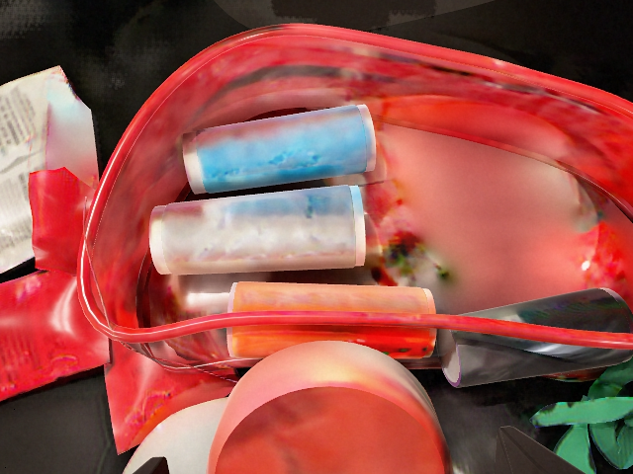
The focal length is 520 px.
[INFO] the white thread spool at x=252, y=227 width (real): 21 millimeters
[INFO] the white thread spool at x=252, y=227 end-to-end length: 56 millimeters
[INFO] straight-line distance the dark grey thread spool at x=474, y=359 to the white thread spool at x=252, y=227: 64 millimeters
